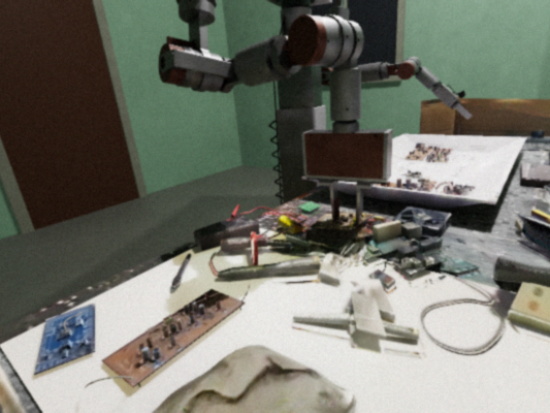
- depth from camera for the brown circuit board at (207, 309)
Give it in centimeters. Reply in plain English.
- The range from the camera to the brown circuit board at (207, 309) is 41.3 centimeters.
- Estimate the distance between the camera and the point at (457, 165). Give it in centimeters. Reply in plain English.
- In this image, the depth of the point at (457, 165) is roughly 96.2 centimeters.
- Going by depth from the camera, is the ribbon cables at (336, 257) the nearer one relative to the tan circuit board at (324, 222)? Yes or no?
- yes
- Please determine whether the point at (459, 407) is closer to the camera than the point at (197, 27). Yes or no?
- yes
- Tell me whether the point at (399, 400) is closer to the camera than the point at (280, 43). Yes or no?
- yes
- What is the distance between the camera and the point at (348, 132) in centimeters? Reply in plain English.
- The z-distance from the camera to the point at (348, 132) is 54.2 centimeters.
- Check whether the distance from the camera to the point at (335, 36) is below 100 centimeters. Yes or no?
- yes
